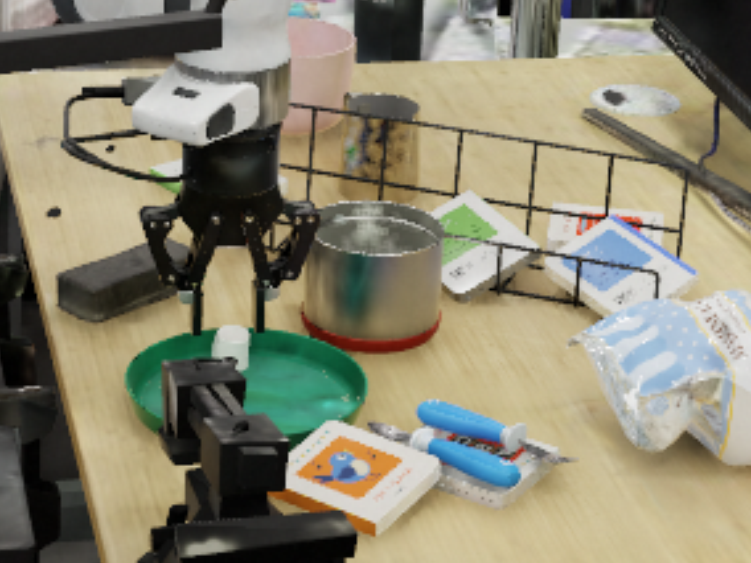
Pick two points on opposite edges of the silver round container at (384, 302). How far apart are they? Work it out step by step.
Physical span ≈ 11.0 cm
Edges: (304, 274), (441, 280)
Span in the image = √((441 − 304)² + (280 − 274)²) = 137 px
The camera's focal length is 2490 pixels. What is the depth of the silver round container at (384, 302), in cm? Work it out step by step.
Distance from the camera = focal length × physical span / span in the image = 2490 × 11.0 / 137 = 199.9 cm
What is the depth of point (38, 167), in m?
2.344
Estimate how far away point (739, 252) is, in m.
2.208
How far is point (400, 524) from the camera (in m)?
1.732
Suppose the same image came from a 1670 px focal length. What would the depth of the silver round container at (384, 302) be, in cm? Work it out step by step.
Distance from the camera = focal length × physical span / span in the image = 1670 × 11.0 / 137 = 134.1 cm
